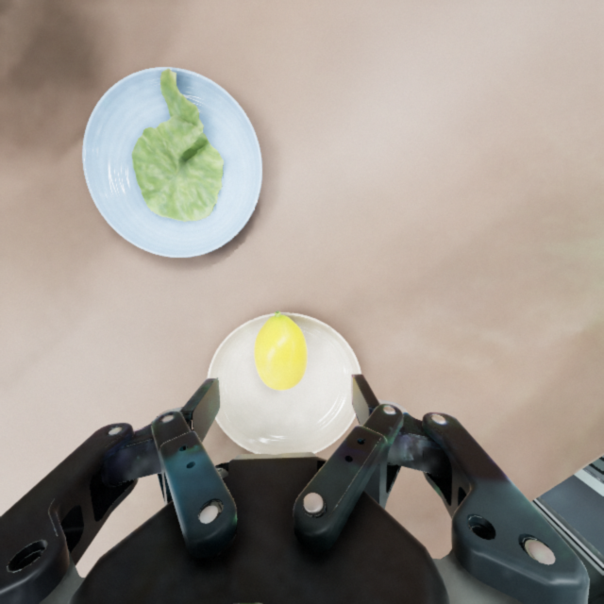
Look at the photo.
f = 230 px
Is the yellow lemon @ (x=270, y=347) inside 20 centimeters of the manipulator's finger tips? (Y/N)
Y
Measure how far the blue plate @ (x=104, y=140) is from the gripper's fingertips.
That's about 34.1 centimeters.
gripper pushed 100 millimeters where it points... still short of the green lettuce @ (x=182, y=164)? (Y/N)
Y
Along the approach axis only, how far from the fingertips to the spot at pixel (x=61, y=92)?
Approx. 15.4 centimeters.
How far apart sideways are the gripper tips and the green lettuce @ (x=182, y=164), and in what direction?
Around 13.2 centimeters left.
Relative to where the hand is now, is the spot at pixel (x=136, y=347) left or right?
For the spot at pixel (x=136, y=347), it's left.
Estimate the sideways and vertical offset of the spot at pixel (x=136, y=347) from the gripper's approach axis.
It's 21.5 centimeters left and 2.7 centimeters down in the gripper's frame.
